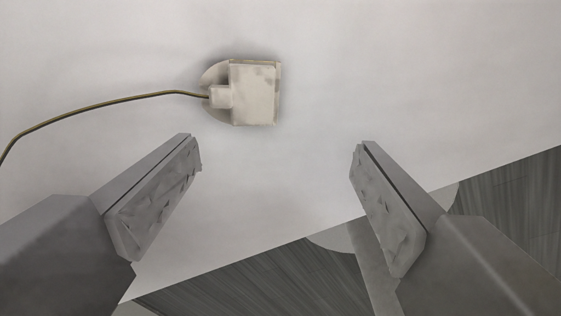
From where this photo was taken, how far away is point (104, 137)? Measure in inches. Roughly 5.3 in.
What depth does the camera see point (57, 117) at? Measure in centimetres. Approximately 9.1 cm.
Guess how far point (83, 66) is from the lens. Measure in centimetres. The camera is 11.2 cm from point (83, 66).
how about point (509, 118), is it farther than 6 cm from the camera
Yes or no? Yes.
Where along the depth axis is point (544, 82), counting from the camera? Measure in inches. Roughly 4.1 in from the viewpoint.
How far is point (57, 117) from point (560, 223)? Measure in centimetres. The distance is about 201.8 cm.
